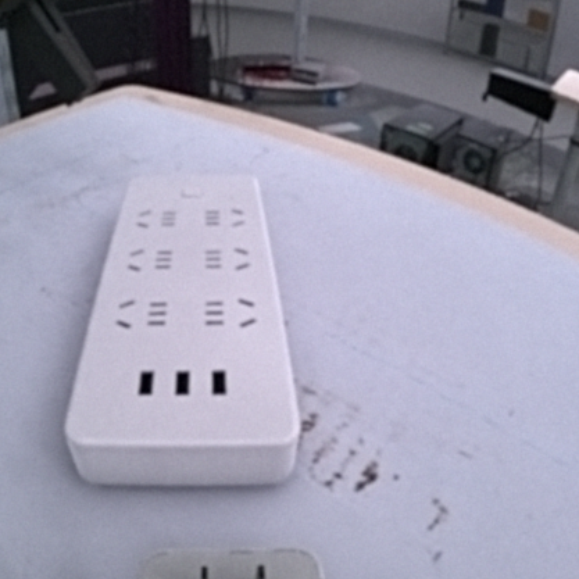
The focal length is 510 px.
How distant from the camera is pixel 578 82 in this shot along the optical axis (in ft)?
4.255

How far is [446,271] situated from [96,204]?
25.0 cm

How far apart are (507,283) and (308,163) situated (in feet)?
0.661

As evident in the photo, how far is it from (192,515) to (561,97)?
50.76 inches

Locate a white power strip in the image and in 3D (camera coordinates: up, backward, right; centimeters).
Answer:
(161, 356), at (-2.7, -19.7, -5.1)

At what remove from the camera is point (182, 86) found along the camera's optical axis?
141.2 cm

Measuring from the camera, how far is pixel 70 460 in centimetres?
18.4

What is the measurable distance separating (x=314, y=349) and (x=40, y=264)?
0.577 feet

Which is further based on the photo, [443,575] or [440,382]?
[440,382]

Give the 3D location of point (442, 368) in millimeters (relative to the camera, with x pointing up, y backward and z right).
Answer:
(-39, -249, 78)

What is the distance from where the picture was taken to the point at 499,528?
17.9cm

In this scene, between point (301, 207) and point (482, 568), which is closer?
point (482, 568)

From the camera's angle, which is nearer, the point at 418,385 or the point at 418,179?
the point at 418,385

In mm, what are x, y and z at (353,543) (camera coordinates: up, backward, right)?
(-93, -171, 26)

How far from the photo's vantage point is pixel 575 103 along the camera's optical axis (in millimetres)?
1069

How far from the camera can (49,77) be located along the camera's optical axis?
289 millimetres

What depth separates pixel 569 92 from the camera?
1123mm

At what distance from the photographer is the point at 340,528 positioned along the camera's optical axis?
176 millimetres
